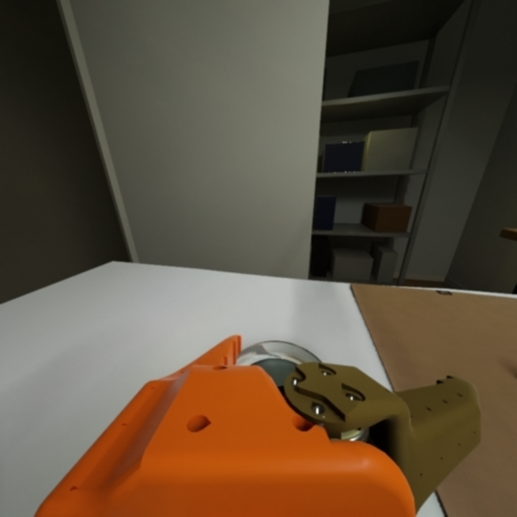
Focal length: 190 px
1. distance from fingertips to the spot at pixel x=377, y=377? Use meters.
Around 0.090 meters, I'd say.
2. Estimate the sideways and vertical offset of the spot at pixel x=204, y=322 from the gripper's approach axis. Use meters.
Go 0.058 meters left and 0.013 meters down.
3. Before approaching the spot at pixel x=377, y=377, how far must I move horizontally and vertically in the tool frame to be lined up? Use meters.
You'd move 0.084 meters right and 0.031 meters down.
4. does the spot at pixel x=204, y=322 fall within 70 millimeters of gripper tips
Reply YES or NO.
NO
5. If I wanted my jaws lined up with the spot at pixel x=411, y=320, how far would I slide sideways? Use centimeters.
Estimate: 15.2 centimeters right.
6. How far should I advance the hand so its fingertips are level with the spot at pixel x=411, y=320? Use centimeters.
About 6.0 centimeters.
